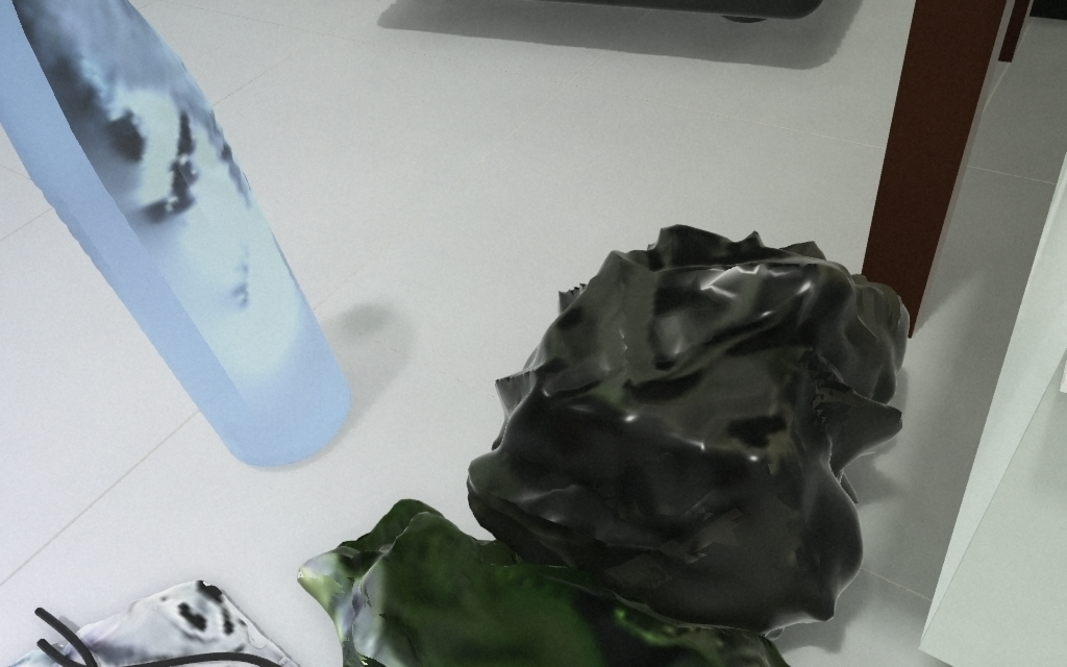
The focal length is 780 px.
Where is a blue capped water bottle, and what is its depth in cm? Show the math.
Position in the image: (220, 338)
Edge pixels: (95, 266), (242, 171)
Apparent span = √((242 - 95)² + (266 - 171)²) = 175 px
Actual span ≈ 7.7 cm
Distance = focal length · actual span / apparent span = 780 · 7.7 / 175 = 34.3 cm
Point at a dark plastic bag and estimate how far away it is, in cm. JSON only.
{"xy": [710, 498], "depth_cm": 28.5}
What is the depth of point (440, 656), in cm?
30.5
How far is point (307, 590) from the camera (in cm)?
36.3
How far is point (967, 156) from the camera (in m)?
0.387
